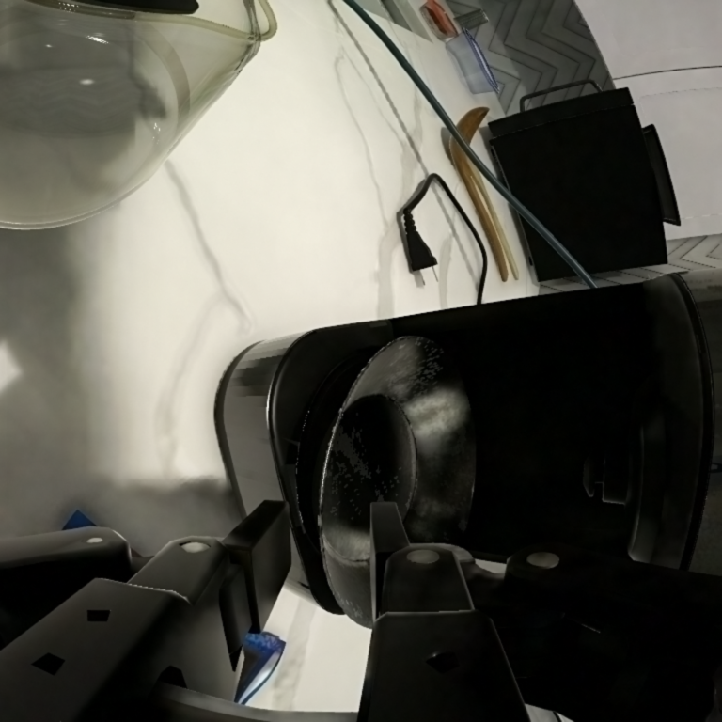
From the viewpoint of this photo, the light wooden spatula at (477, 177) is 497 mm away.
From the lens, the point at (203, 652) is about 31 mm away.
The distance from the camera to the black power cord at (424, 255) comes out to 291 mm.
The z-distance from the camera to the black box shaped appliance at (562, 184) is 579 mm.
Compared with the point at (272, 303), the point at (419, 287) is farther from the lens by 129 mm.
